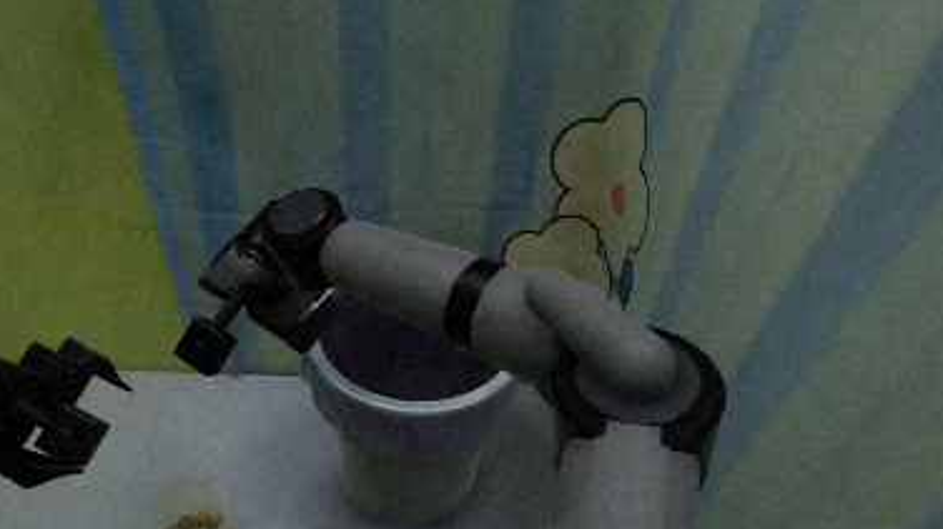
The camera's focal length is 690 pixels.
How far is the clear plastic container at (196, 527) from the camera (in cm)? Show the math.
Physical size ≈ 10.3 cm
Opposite edges: (142, 518), (230, 518)
Apparent size = 230 - 142 = 88 px
Depth = focal length × physical size / apparent size = 690 × 10.3 / 88 = 80.8 cm
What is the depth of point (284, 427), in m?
1.069
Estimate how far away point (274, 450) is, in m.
1.038
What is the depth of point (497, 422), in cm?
83.6
